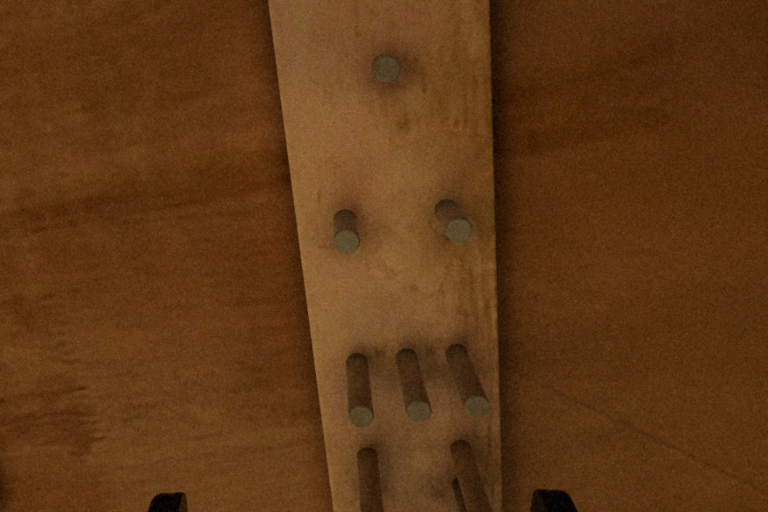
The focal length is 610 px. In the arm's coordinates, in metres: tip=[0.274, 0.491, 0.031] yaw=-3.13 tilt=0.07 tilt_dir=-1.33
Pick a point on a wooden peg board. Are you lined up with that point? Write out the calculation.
Wooden peg board: at (379, 114)
Going straight down, the gripper lands at: (350, 384)
Error right in the image ≈ 0.006 m
Error up in the image ≈ 0.077 m
Image right, in the arm's axes = (cos(yaw), sin(yaw)) = (cos(-3.13), sin(-3.13)) = (-1.000, -0.012)
Image up, in the arm's axes = (-sin(yaw), cos(yaw)) = (0.012, -1.000)
Move = error right · image right + error up · image up = 0.006 · (-1.000, -0.012) + 0.077 · (0.012, -1.000) = (-0.005, -0.077) m
Goal = tip + move = (0.274, 0.491) + (-0.005, -0.077) = (0.269, 0.414) m
Length of the move = √((-0.005)² + (-0.077)²) = 0.077 m
Lined up (within 0.02 m)? 0.077 ≥ 0.02, so no
